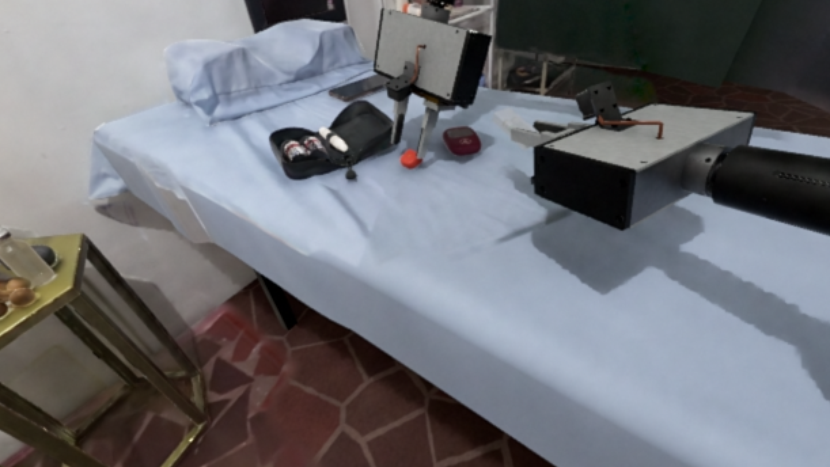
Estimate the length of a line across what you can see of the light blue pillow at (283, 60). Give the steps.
Real size ≈ 46.0 cm
Opposite edges: (172, 89), (359, 42)
Apparent size = √((359 - 172)² + (89 - 42)²) = 193 px
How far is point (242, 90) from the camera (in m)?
0.75
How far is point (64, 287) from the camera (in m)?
0.64
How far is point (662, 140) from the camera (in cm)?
25.5
